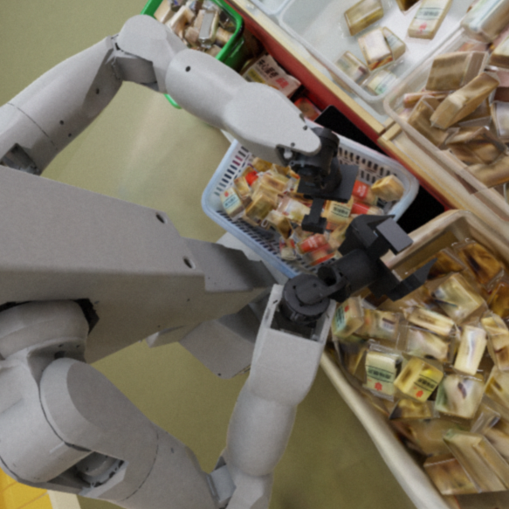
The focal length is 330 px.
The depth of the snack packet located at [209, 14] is 94.2 cm.
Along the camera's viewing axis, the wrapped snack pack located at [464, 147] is 48.1 cm out.
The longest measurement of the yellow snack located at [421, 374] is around 8.9 cm.
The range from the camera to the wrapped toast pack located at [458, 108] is 45.3 cm.
